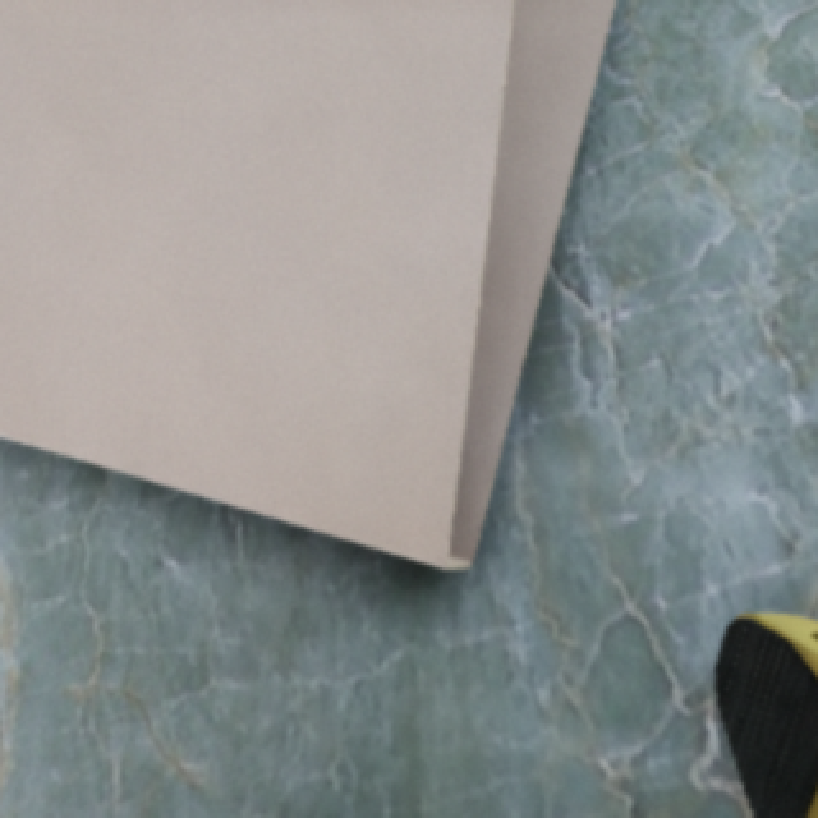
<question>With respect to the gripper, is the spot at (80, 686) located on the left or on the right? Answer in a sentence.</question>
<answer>Relative to my fingers, the spot at (80, 686) is on my left.</answer>
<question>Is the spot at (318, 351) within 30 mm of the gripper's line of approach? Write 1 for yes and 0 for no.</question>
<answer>1</answer>
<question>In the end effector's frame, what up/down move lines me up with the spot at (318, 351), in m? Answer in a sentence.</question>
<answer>The gripper's vertical error to the spot at (318, 351), expressed in its own frame, is 0.017 m up.</answer>
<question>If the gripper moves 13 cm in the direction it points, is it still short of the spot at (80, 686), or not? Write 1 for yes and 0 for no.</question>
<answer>0</answer>
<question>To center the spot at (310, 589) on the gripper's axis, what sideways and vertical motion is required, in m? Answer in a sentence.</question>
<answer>The in-plane displacement from the gripper axis to the spot at (310, 589) amounts to 0.006 m left and 0.042 m down.</answer>
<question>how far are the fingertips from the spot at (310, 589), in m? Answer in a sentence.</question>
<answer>The spot at (310, 589) is located 0.075 m from the end effector's fingertips.</answer>
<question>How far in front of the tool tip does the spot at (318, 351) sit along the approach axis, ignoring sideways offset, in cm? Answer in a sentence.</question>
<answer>The gripper's remaining advance to be level with the spot at (318, 351) is 5.7 cm.</answer>
